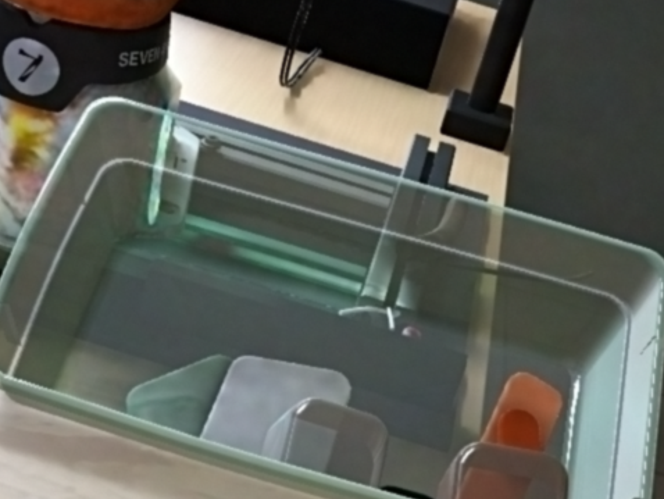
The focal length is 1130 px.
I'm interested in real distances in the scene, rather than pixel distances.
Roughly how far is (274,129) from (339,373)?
1.387 ft

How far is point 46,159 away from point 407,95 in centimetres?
62.7

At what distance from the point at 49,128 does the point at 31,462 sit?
23.0 cm

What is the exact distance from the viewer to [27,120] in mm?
685

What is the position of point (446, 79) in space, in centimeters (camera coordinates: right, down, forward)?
(13.5, -19.9, 133.4)

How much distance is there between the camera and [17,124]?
2.254 ft

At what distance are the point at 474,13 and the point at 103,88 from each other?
40.08 inches

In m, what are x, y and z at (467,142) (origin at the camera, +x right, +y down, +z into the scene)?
(0.141, -0.111, 1.177)

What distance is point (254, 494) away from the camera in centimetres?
55.4

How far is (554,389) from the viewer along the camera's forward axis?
69.5cm

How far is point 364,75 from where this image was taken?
1.275 meters

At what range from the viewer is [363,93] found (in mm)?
1225

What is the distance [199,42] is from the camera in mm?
1235

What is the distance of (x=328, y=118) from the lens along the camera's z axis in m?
1.139

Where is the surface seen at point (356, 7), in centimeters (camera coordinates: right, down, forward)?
(2.7, -26.5, 125.2)

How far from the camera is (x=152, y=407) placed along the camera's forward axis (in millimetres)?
653
